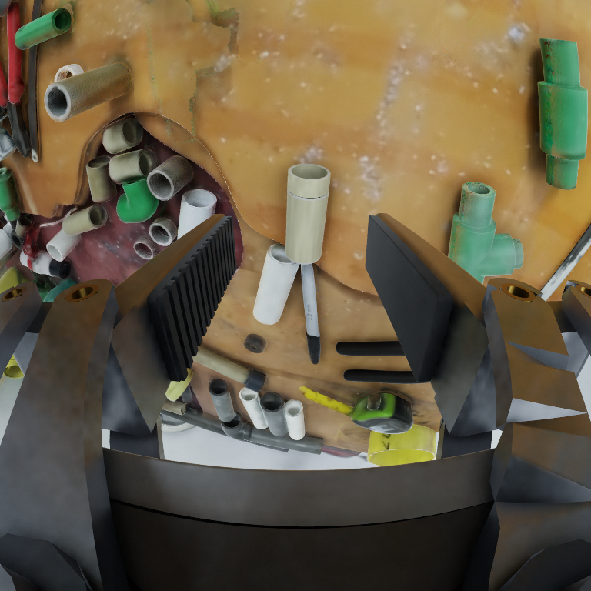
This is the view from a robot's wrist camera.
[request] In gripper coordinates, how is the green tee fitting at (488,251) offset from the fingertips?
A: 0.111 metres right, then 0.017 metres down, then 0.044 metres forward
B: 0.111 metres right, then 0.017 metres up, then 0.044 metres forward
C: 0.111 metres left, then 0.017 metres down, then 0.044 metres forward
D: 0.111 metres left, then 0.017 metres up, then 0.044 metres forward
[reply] A
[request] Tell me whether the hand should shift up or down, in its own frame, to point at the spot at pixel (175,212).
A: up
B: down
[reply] B
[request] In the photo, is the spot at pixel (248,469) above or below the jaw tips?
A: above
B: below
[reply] B
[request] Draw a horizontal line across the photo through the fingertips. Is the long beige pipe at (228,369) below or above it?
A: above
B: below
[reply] B
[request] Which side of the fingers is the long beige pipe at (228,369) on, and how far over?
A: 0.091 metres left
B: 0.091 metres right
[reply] A
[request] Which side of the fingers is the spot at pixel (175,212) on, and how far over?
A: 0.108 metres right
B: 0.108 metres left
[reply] B
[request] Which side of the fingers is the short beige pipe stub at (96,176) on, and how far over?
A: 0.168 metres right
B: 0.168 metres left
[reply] B
